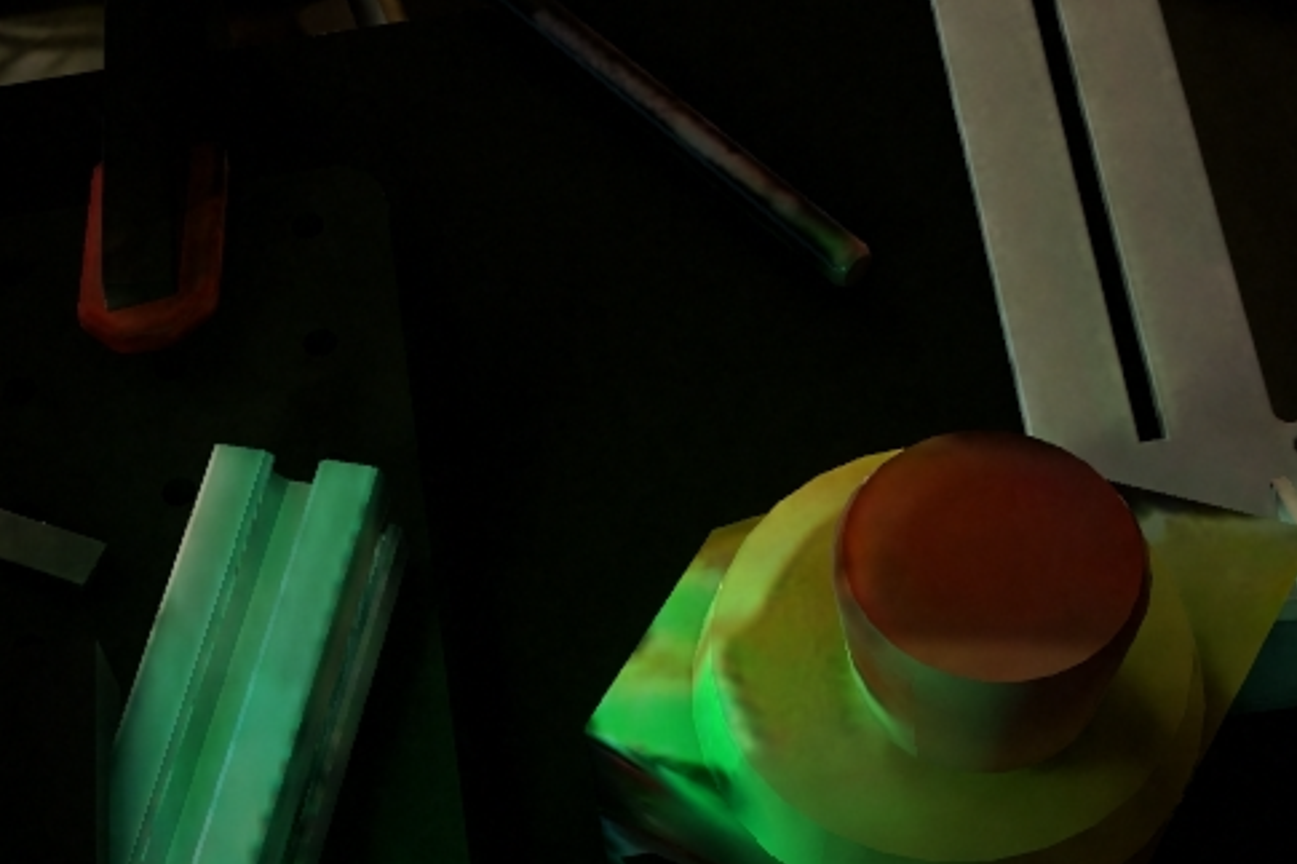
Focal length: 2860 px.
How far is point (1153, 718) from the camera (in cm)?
38.2
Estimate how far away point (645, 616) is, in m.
0.469
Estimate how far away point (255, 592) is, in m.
0.439
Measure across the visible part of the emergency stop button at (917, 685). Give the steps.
Actual size ≈ 7.8 cm
Edge pixels: (686, 572), (1173, 811)
Size in the image = √((1173 - 686)² + (811 - 572)²) = 542 px
